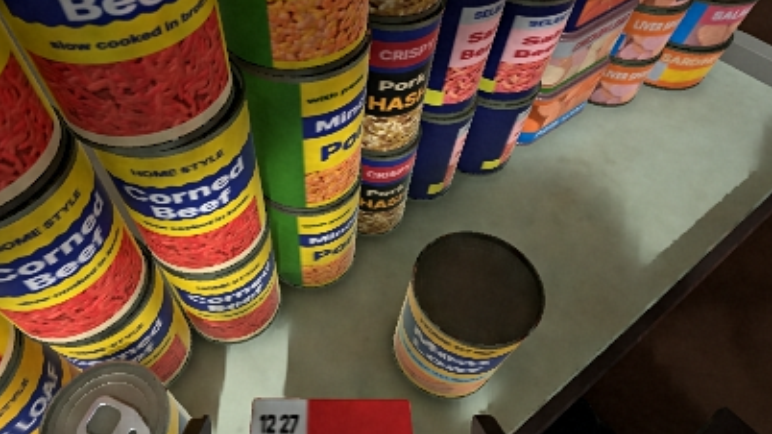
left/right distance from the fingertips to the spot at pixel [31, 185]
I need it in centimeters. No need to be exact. left 10 centimeters
